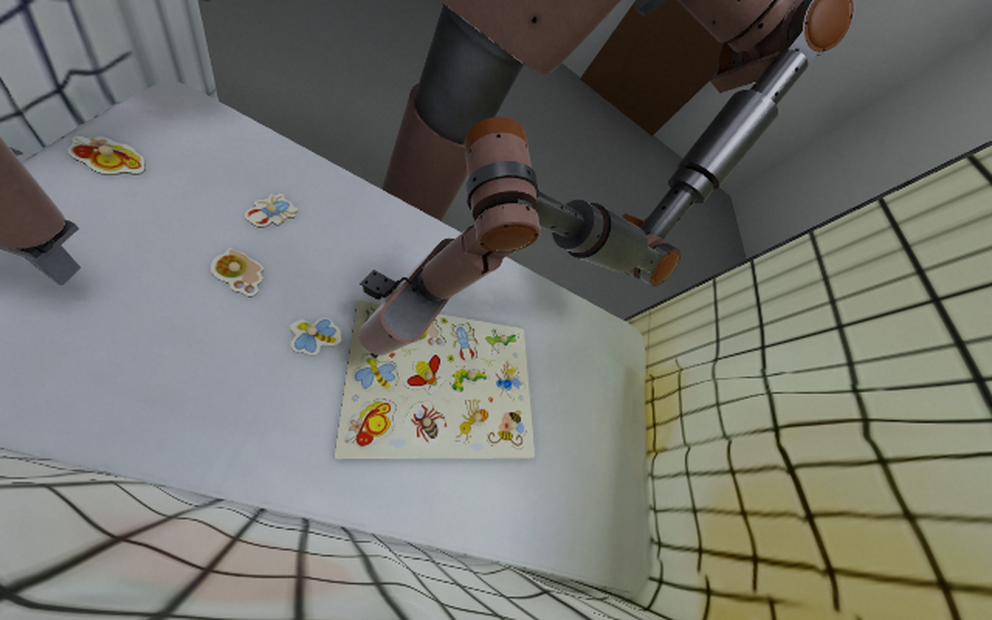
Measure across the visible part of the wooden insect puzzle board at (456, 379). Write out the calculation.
Physical span ≈ 29.7 cm
Edges: (346, 379), (528, 379)
Apparent span = 528 − 346 = 182 px
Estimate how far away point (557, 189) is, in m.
2.196
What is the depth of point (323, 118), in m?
1.544
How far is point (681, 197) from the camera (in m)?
0.489
